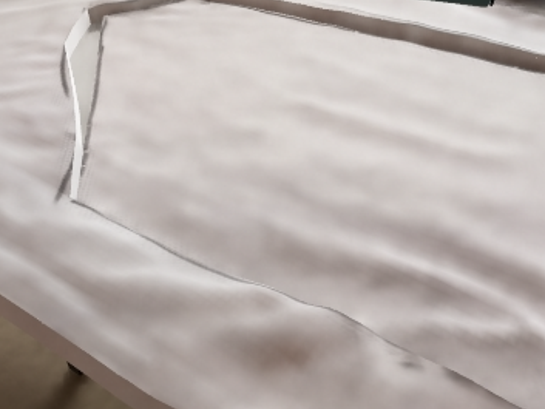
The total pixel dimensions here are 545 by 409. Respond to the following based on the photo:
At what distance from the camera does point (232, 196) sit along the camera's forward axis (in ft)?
1.79

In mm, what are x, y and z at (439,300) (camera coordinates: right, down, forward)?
(88, 50, 448)

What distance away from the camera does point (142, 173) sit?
1.914ft

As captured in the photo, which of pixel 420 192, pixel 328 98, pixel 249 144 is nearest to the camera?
pixel 420 192

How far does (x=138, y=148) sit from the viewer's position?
61.1 cm

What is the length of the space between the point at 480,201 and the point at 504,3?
10.47 inches

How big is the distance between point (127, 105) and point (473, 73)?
263mm

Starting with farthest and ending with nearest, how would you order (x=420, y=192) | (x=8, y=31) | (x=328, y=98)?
(x=8, y=31) > (x=328, y=98) > (x=420, y=192)

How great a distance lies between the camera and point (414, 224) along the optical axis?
49.7 centimetres

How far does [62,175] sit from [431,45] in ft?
1.01

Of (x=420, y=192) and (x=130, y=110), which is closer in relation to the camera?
(x=420, y=192)

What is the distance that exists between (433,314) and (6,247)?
0.849 feet

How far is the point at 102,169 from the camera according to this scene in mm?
595

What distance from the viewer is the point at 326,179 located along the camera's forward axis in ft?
1.79

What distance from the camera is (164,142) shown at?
2.006 feet

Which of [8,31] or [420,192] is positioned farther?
[8,31]

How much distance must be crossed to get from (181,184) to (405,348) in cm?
20.6

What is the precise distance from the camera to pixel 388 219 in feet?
1.65

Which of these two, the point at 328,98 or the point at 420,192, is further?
the point at 328,98

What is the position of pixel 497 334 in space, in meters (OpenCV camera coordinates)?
(0.111, 0.064, 0.419)

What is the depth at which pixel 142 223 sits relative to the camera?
1.779 ft

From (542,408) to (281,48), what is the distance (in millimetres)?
408

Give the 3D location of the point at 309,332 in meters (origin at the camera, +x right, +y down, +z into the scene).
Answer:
(0.018, 0.063, 0.427)
